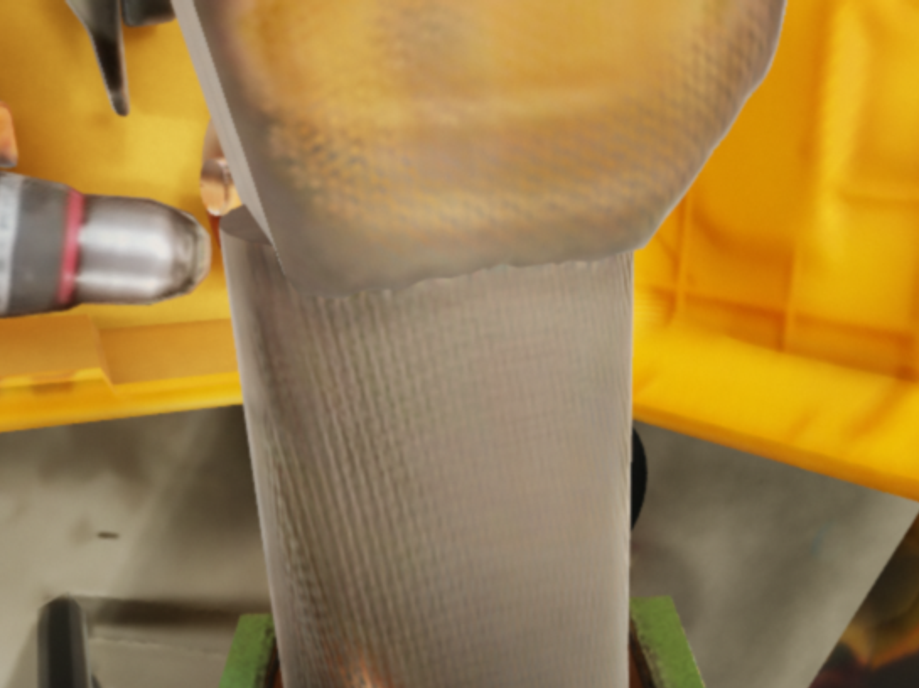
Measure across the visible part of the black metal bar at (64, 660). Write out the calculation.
Actual size ~ 5.9 cm
Opposite edges: (37, 660), (88, 660)
Size in pixels = 88 - 37 = 51 px
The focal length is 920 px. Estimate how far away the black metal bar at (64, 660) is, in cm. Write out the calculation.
Distance from the camera = focal length * actual size / size in pixels = 920 * 5.9 / 51 = 106.4 cm
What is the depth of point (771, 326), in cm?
30.4
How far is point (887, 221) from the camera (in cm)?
27.3
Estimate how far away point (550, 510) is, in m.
0.10
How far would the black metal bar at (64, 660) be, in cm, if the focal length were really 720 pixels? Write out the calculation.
Distance from the camera = focal length * actual size / size in pixels = 720 * 5.9 / 51 = 83.3 cm
